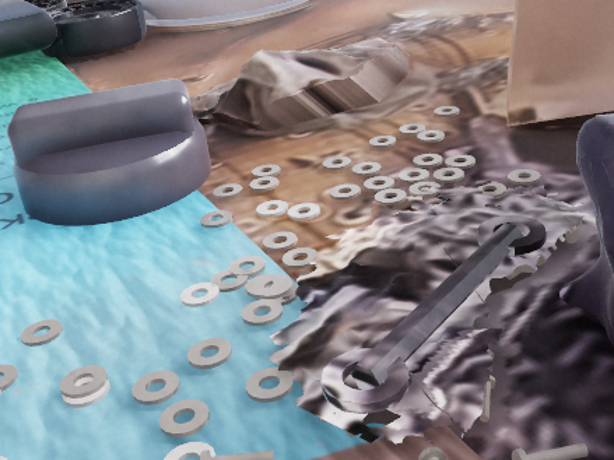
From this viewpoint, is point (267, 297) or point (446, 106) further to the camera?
point (446, 106)

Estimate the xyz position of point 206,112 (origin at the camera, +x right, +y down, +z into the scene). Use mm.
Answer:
(-41, -48, 314)

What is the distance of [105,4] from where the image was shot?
48.3cm

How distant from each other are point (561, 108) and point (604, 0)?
4.6 centimetres

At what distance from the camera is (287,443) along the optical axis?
138mm

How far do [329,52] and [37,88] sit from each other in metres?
0.163

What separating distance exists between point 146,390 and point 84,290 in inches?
2.09

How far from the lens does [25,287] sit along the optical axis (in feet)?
0.668

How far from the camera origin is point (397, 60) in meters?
0.334

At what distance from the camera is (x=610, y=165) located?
12.7 centimetres

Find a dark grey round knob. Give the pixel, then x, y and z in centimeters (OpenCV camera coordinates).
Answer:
(83,183), at (-6.5, -1.4, 22.6)

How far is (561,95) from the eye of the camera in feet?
0.850

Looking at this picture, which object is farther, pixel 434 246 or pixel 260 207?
pixel 260 207

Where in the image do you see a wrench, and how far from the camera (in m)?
(376, 376), 0.130 m

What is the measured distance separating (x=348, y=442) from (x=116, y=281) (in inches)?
3.45

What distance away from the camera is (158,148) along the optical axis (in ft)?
0.768

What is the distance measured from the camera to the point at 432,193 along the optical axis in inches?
8.76

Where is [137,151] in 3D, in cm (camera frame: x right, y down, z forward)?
(-5.1, -2.4, 23.2)

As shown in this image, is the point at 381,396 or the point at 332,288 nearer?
the point at 381,396
